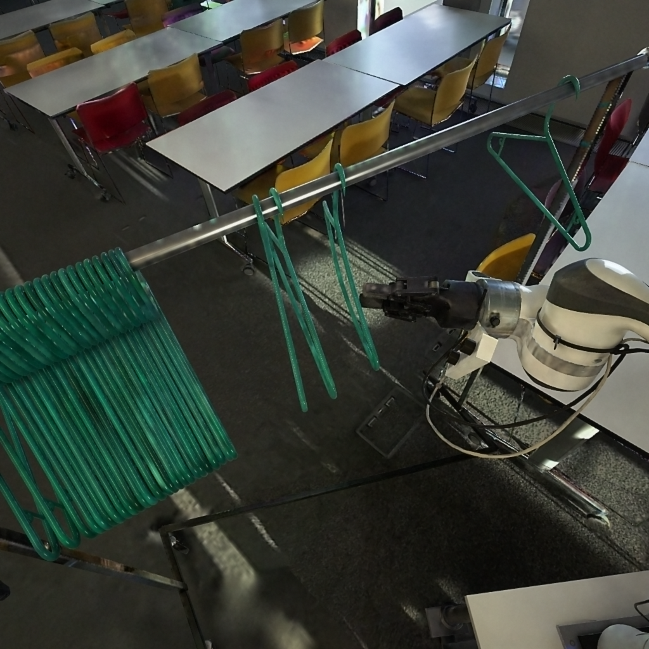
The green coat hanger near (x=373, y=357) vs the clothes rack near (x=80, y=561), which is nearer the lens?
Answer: green coat hanger
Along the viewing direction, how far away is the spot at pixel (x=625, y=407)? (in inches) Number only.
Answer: 48.8
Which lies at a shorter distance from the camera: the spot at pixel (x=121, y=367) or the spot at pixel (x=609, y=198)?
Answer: spot at pixel (x=121, y=367)
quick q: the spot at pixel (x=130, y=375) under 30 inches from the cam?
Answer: Yes.
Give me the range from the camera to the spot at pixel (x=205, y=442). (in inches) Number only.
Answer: 20.6
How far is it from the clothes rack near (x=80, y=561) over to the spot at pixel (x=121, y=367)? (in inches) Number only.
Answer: 27.0
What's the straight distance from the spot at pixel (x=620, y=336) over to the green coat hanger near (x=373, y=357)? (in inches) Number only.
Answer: 11.9
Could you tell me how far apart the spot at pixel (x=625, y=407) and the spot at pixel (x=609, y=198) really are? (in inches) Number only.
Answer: 43.7
